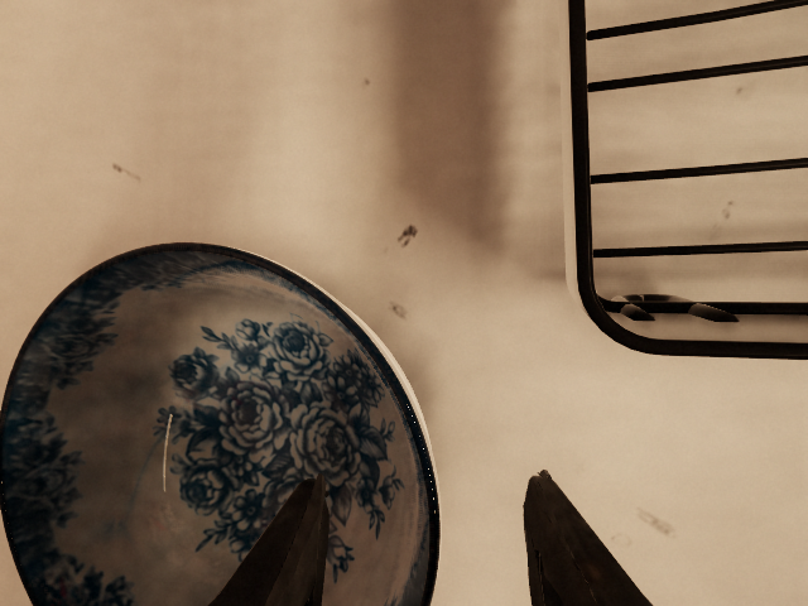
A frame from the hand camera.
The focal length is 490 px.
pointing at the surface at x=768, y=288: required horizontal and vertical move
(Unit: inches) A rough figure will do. Right 4 in / up 1 in
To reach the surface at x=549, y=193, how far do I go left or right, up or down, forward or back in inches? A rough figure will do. Right 1 in / up 2 in / forward 3 in
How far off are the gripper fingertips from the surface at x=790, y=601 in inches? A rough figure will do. 4 in
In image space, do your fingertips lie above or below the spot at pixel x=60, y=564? Above
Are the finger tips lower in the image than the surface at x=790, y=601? No
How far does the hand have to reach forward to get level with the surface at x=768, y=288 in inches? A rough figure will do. 2 in
